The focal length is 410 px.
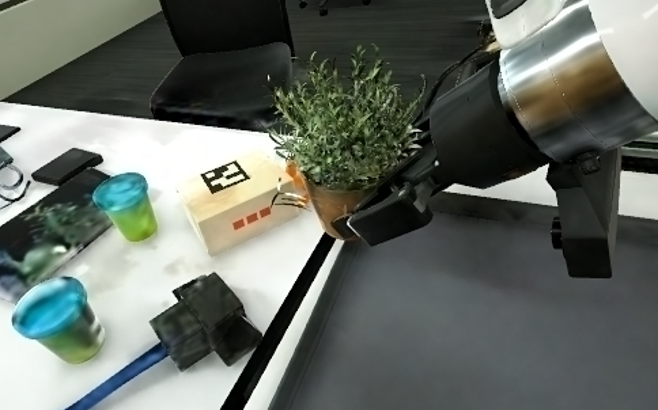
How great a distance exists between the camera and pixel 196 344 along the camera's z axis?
0.377m

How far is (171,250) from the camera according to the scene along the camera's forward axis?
522 mm

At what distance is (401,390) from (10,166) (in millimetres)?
790

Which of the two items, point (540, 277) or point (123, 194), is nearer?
point (540, 277)

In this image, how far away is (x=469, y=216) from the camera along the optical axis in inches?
20.33

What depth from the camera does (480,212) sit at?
0.512 m

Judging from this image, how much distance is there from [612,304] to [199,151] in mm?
604

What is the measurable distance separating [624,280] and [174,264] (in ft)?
1.576

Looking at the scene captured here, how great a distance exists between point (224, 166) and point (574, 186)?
15.92 inches

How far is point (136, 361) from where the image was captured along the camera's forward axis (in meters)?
0.364

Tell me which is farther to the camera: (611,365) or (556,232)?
(611,365)

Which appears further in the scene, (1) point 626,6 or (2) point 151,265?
(2) point 151,265

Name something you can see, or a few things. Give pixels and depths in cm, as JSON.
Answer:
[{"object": "potted plant", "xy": [355, 150], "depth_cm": 33.0}, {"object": "ladle", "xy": [193, 331], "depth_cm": 36.9}]

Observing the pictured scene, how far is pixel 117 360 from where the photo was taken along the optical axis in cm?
39.5

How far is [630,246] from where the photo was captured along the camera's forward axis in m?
0.467

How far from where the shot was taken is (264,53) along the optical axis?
5.402 ft

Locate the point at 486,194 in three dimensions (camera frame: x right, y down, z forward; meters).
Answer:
(0.189, -0.010, 0.551)

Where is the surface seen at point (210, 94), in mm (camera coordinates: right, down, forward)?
(-427, -387, 1433)
